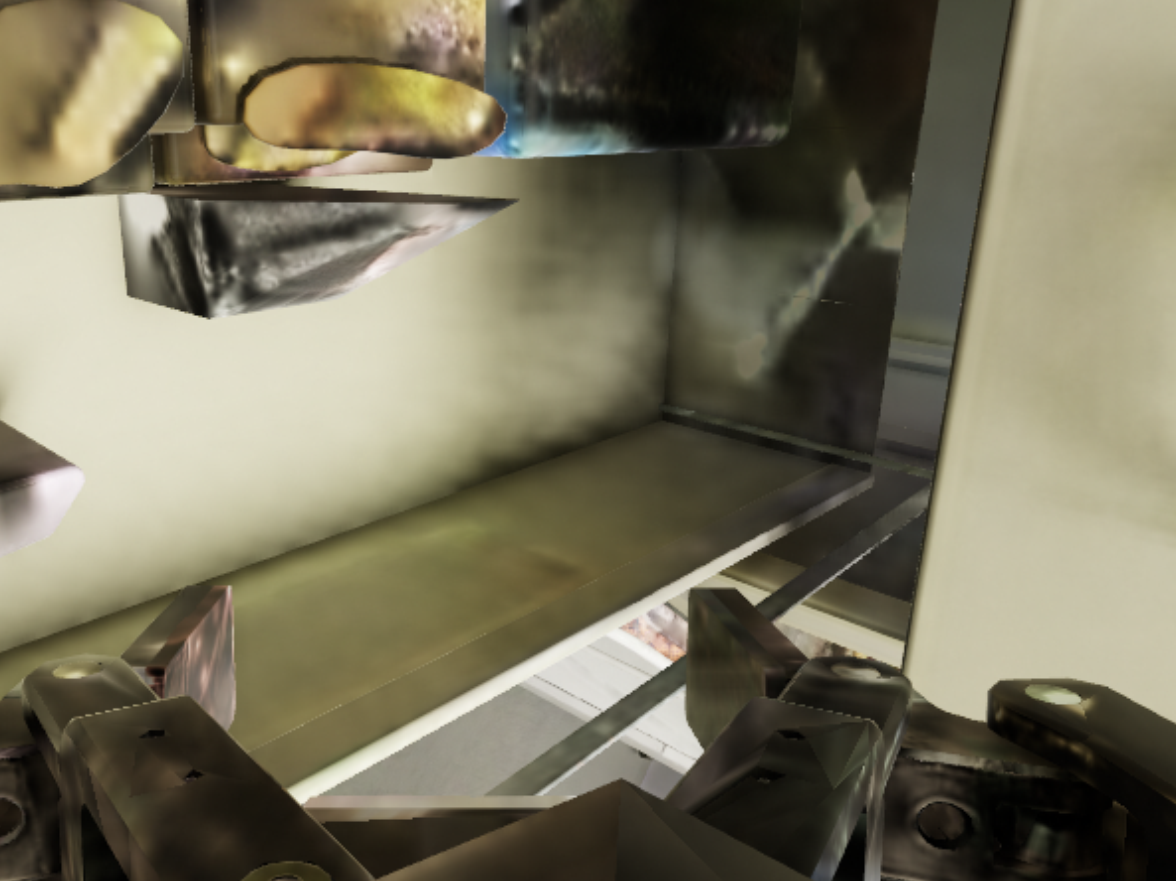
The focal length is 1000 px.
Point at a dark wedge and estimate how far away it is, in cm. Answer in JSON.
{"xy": [296, 235], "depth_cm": 36.7}
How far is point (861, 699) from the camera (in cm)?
10.3
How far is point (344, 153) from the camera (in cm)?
37.3
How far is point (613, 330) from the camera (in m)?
0.671
